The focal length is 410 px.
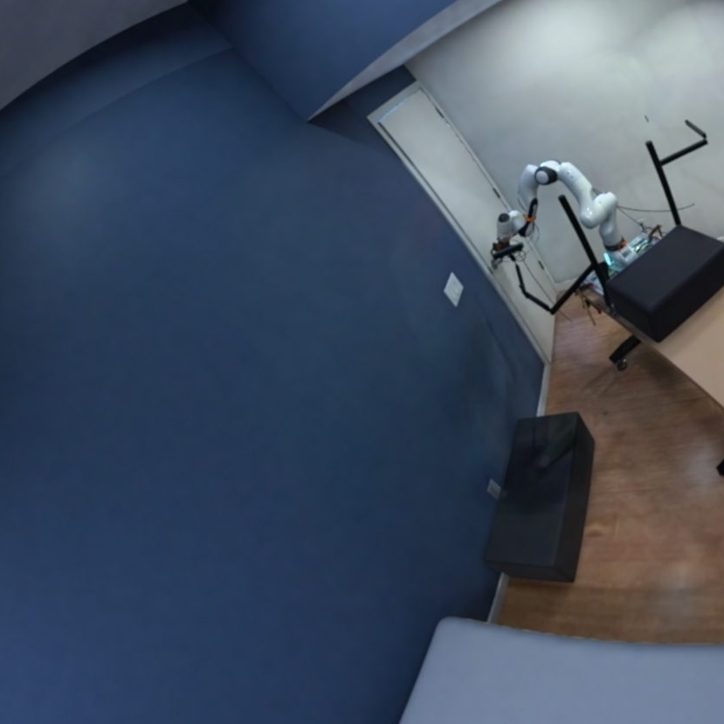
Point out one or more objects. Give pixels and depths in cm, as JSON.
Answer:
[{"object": "black box", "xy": [561, 457], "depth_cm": 188.3}]

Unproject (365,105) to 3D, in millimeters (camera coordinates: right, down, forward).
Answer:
(-1, -1377, 1896)

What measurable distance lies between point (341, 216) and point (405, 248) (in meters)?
0.388

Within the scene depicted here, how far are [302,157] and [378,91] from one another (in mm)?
938

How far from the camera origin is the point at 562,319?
118.91 inches

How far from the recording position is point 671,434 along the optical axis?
178.2 centimetres

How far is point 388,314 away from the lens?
5.558 feet

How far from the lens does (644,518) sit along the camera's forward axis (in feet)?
5.319

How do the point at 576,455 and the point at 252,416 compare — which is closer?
the point at 252,416

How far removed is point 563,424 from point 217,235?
189.8 cm

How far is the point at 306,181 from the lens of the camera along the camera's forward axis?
4.980ft

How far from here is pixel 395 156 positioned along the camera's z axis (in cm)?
197.2

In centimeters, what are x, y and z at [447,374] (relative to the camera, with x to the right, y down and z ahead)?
(40.4, 5.8, 189.9)

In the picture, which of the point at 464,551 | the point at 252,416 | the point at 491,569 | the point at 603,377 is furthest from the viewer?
the point at 603,377

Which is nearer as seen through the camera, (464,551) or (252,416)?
(252,416)

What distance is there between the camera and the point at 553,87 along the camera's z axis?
6.630ft

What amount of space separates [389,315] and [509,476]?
1111mm

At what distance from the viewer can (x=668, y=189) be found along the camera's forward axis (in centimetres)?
139.2
